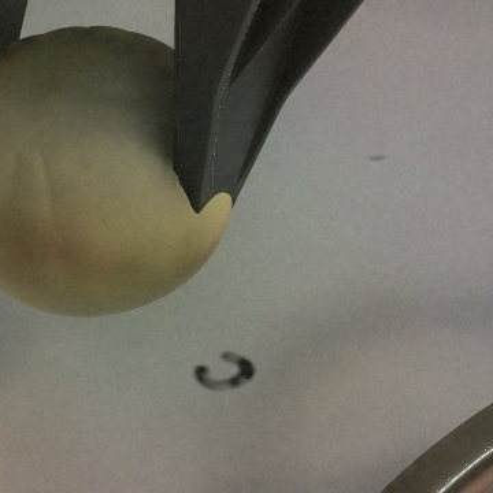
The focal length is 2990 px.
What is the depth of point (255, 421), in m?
0.56
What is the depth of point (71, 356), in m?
0.57
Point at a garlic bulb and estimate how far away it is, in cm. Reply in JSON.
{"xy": [45, 159], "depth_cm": 48.6}
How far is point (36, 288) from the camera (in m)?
0.49
